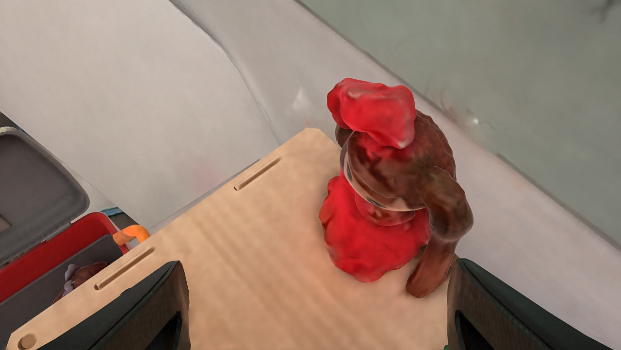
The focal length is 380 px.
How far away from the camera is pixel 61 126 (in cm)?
107.8

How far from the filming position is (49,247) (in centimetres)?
37.6

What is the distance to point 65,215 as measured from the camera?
37.9cm

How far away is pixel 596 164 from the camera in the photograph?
293 mm

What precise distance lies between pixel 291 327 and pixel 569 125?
0.834 ft

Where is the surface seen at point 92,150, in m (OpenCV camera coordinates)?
(-0.607, -0.068, 1.071)

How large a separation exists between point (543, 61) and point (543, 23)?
0.028 meters

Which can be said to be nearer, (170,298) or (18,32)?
(170,298)

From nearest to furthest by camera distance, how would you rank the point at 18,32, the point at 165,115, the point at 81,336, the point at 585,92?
1. the point at 81,336
2. the point at 585,92
3. the point at 165,115
4. the point at 18,32

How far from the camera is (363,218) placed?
216 millimetres

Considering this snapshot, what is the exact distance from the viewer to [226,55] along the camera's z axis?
0.733 metres

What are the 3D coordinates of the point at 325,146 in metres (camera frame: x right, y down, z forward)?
(0.010, -0.019, 0.257)

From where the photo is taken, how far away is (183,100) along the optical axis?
0.836 m

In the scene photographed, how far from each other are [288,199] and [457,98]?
8.48 inches

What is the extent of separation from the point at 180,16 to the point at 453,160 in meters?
0.710

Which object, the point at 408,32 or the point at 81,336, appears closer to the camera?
the point at 81,336

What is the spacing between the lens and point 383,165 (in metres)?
0.157
